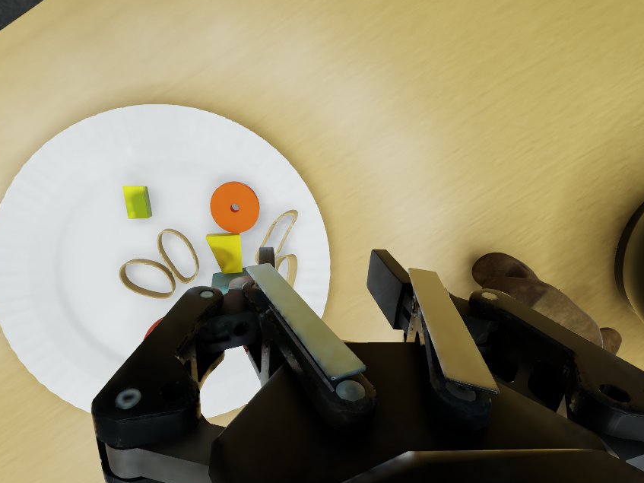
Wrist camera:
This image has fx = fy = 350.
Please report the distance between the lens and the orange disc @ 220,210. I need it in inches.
9.0 inches.

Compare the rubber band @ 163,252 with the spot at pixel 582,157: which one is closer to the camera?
The rubber band @ 163,252.

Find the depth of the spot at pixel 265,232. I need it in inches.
9.9 inches.

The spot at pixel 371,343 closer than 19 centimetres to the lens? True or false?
True.

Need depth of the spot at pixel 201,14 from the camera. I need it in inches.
8.7 inches.

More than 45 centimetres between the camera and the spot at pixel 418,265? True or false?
False.

